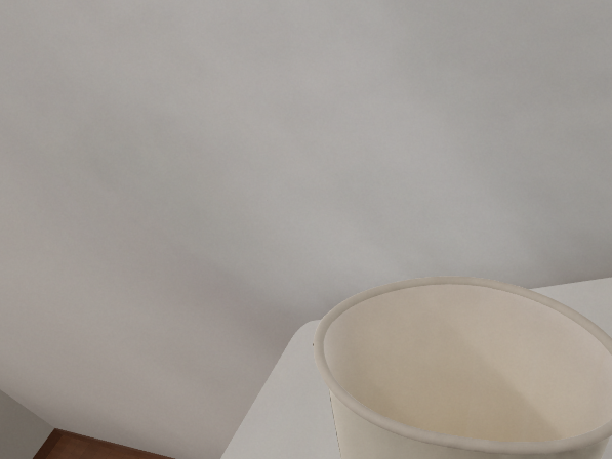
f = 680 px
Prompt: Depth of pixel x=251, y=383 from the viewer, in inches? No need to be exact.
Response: Roughly 51 inches.

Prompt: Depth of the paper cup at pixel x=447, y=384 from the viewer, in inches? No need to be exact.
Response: Roughly 8 inches.

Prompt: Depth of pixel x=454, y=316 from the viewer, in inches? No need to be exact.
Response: Roughly 8 inches.

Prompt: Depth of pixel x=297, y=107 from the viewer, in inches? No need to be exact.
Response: Roughly 23 inches.

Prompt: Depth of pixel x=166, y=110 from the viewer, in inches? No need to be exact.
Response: Roughly 27 inches.

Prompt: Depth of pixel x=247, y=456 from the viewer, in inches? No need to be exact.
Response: Roughly 30 inches.

